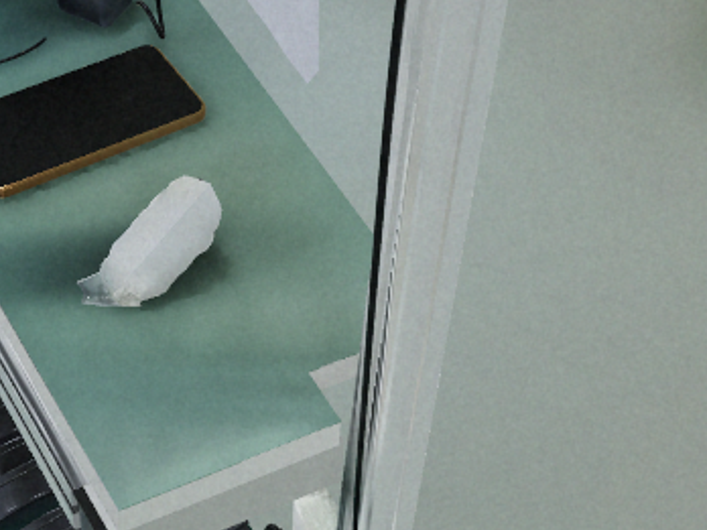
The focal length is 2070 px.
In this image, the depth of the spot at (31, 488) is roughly 1.4m.
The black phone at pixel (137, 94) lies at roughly 1.3m from the camera.
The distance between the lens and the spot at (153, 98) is 1.3m.
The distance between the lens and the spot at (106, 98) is 1.3m.
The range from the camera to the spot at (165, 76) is 1.3m.
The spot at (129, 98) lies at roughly 1.3m from the camera.
